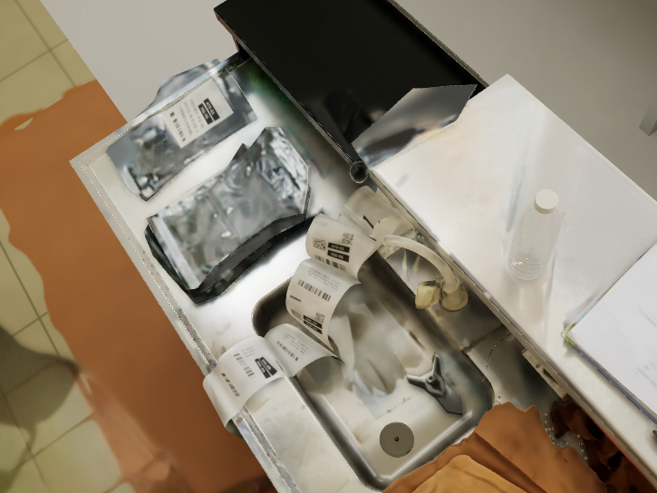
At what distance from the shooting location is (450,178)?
1.187 metres

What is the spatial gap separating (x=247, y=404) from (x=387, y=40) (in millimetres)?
792

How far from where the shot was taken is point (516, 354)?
1275 millimetres

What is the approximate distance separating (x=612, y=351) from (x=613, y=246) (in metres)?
0.177

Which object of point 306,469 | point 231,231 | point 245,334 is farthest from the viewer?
point 231,231

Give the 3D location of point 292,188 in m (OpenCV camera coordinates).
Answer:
(-0.079, -0.125, 1.478)

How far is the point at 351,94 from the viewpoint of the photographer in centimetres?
137.0

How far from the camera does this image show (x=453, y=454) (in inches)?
43.88

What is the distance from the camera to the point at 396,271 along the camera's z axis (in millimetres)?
1376

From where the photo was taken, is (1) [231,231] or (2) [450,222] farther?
(1) [231,231]

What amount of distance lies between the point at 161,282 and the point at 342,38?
2.112ft

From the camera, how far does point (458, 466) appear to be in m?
1.099

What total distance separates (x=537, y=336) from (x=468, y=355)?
0.252 m

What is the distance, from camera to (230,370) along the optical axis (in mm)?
1303

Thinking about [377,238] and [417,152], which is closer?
[417,152]

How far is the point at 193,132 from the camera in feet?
5.197

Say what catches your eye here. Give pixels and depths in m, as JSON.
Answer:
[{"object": "silver-grey bag", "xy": [259, 180], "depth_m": 1.498}, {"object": "clear plastic bottle", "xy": [532, 258], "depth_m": 1.008}, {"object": "curved cream tube", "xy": [412, 245], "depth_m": 1.168}, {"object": "black-rimmed pouch", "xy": [219, 275], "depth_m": 1.418}]

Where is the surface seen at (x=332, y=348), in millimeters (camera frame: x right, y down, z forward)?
(7, 209, 1397)
